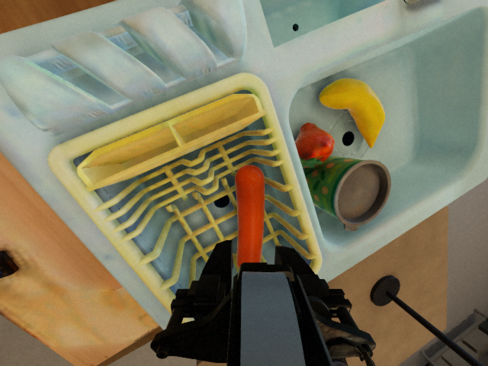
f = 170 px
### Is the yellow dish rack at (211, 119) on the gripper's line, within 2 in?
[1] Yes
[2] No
[2]

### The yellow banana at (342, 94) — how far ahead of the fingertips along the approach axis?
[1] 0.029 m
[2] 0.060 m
[2]

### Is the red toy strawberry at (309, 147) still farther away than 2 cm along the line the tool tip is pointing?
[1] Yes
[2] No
[1]

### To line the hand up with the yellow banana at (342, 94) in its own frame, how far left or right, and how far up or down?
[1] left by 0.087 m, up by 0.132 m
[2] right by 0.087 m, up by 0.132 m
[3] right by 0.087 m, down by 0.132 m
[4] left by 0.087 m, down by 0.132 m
[2]

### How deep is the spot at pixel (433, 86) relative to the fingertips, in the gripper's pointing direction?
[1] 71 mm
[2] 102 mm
[2]

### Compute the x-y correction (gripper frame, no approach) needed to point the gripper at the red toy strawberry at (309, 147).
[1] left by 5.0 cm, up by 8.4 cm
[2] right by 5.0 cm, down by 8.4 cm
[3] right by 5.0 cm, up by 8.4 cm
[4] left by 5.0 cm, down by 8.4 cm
[3]

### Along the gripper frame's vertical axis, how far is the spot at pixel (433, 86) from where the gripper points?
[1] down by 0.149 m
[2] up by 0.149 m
[2]

